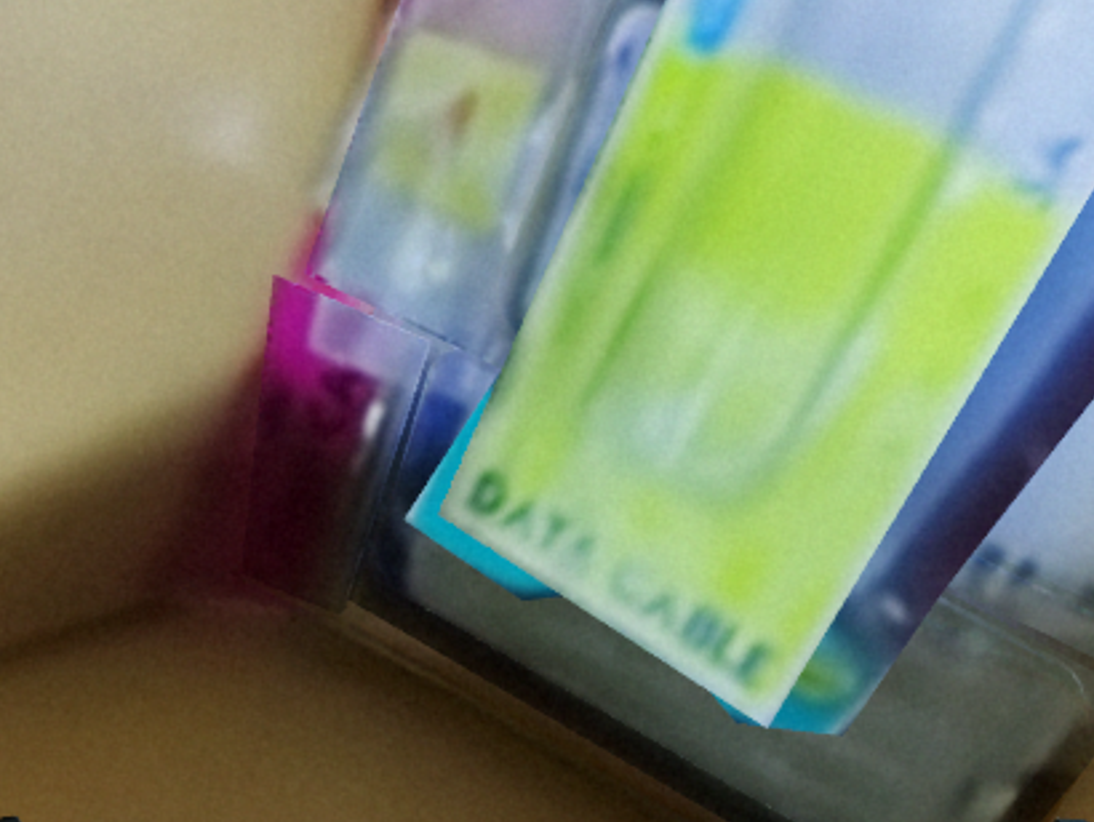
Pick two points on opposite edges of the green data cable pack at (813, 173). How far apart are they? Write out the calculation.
True span ≈ 7.9 cm
Opposite edges: (635, 66), (1024, 301)
Span in the image = √((1024 - 635)² + (301 - 66)²) = 454 px
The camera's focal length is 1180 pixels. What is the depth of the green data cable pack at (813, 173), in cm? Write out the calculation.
Distance = focal length × true span / span in the image = 1180 × 7.9 / 454 = 20.5 cm
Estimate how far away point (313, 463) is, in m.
0.288
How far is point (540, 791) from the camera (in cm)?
29.4
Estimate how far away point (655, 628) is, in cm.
23.2
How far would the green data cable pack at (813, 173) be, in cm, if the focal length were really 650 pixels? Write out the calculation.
Distance = focal length × true span / span in the image = 650 × 7.9 / 454 = 11.3 cm
